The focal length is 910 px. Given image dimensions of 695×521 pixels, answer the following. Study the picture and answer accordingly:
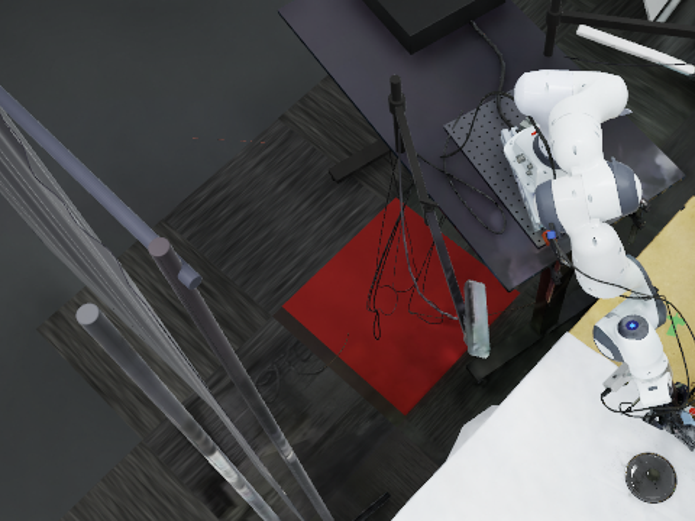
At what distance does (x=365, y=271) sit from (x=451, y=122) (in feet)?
3.000

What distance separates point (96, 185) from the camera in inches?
48.36

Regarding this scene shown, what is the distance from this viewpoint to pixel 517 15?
8.866ft

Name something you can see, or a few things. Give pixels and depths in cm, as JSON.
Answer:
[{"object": "black pot lid", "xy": [639, 472], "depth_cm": 215.3}]

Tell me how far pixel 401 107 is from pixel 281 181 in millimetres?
1279

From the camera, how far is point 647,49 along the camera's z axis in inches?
137.71

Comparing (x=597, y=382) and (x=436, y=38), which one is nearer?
(x=597, y=382)

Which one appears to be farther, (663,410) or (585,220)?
(663,410)

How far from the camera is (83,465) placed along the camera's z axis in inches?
121.58

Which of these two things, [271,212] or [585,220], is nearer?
[585,220]

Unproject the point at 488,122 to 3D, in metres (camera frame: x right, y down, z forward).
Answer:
(0.394, -0.386, 2.519)

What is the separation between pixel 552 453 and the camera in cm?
221.6

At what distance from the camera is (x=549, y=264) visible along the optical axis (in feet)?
7.607

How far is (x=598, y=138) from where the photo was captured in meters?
1.854

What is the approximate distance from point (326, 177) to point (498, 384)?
1.049 metres

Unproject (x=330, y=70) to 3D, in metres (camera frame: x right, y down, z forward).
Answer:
(-0.049, -0.557, 2.662)

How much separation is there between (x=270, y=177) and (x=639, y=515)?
1.955 metres

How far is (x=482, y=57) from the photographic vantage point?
2640 mm
